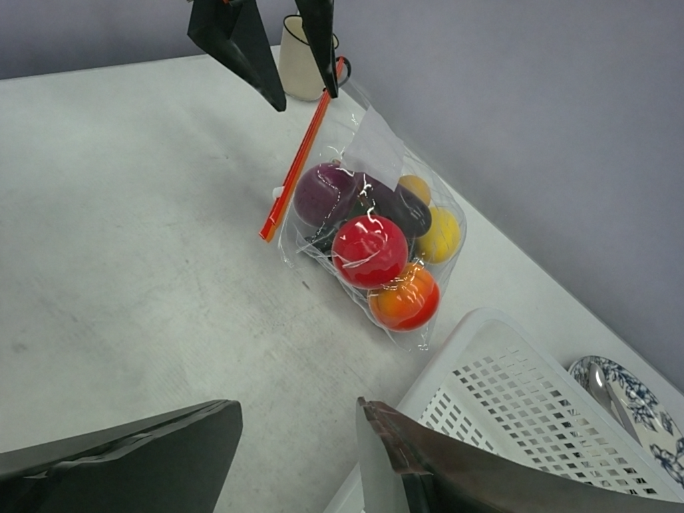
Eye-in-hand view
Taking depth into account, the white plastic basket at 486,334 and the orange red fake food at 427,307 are 6 centimetres apart.
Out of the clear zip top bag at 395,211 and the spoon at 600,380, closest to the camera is the clear zip top bag.
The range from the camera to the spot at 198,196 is 33 centimetres.
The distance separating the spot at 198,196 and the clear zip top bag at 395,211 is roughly 24 centimetres.
